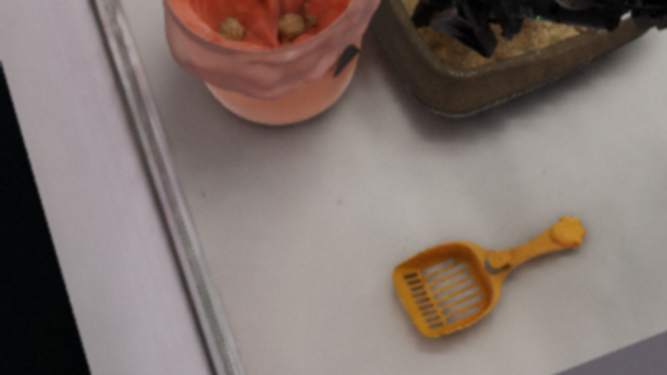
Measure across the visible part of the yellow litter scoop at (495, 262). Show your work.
Actual span ≈ 24.4 cm
Opposite edges: (405, 308), (581, 220)
Span in the image = sqrt((581 - 405)^2 + (308 - 220)^2) = 197 px
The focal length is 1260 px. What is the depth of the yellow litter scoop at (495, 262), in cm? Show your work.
Distance from the camera = focal length * actual span / span in the image = 1260 * 24.4 / 197 = 156.1 cm
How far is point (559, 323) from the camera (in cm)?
151.1
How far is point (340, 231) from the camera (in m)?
1.55
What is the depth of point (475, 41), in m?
1.28
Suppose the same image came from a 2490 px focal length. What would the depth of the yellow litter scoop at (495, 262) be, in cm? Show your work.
Distance from the camera = focal length * actual span / span in the image = 2490 * 24.4 / 197 = 308.4 cm
